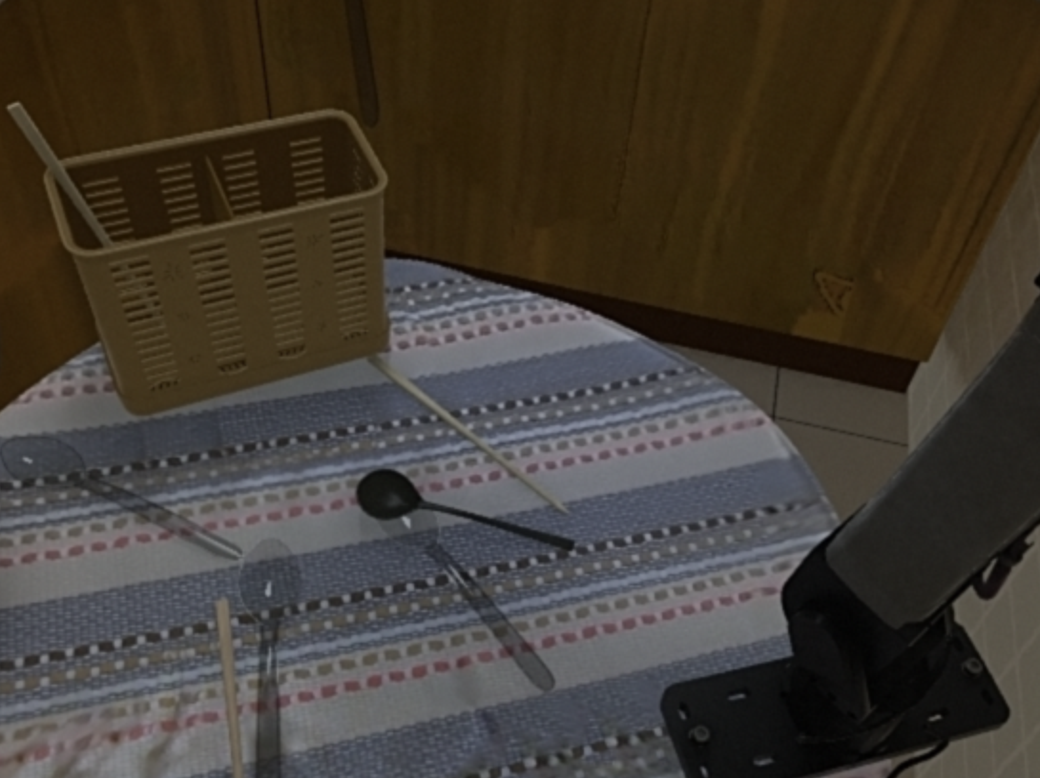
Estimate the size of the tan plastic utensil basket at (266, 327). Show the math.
Actual span ≈ 18.9 cm
Edges: (85, 293), (383, 213)
Span in pixels = √((383 − 85)² + (293 − 213)²) = 309 px
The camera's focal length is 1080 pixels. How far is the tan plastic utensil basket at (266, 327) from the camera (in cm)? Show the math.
Depth = focal length × actual span / span in pixels = 1080 × 18.9 / 309 = 66.1 cm
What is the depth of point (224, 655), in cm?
63.9
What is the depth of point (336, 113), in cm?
72.8
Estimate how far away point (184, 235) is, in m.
0.643
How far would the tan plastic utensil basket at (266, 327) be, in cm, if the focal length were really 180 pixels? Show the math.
Depth = focal length × actual span / span in pixels = 180 × 18.9 / 309 = 11.0 cm
